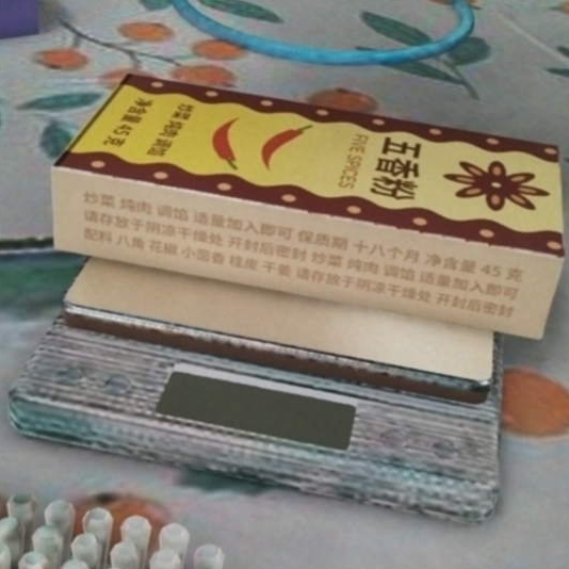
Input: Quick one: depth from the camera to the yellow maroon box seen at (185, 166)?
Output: 247 mm.
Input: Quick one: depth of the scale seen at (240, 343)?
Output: 233 mm.
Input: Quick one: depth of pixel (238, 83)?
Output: 382 mm.
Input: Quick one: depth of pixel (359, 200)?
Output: 241 mm.
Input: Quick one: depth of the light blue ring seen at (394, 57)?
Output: 407 mm.
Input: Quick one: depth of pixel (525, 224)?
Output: 239 mm.
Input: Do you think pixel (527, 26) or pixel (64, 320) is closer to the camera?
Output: Pixel (64, 320).
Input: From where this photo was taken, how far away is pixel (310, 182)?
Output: 246 mm.
